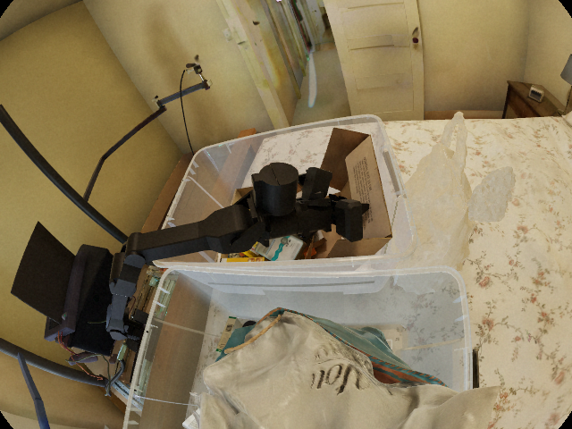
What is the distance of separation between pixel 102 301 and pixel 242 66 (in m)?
1.954

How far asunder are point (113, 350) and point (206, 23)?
7.297 feet

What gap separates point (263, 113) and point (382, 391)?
7.507 feet

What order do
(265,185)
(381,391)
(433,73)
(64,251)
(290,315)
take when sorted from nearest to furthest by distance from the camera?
(381,391)
(290,315)
(265,185)
(64,251)
(433,73)

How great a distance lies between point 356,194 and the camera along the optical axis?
1.687 feet

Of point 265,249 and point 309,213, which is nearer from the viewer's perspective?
point 309,213

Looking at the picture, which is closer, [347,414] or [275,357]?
[347,414]

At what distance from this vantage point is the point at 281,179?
329 mm

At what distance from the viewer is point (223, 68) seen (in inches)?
70.05

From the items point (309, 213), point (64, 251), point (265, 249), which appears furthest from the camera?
point (64, 251)

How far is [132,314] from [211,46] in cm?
200.3

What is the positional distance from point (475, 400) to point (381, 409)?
82 millimetres

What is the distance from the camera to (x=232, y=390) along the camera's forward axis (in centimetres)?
19.7

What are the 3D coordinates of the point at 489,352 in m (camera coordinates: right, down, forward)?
(0.467, 0.317, 0.341)

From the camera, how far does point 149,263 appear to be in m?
0.857

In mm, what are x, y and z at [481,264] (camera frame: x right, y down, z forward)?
(517, 134, 476)

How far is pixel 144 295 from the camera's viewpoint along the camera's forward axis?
29.03 inches

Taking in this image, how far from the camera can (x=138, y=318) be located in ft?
2.067

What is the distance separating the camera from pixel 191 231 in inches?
14.38

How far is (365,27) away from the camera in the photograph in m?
1.299

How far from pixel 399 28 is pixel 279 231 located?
1.833 m

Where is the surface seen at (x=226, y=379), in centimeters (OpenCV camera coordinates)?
(-6.7, 18.6, 21.9)

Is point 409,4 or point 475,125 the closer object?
point 475,125
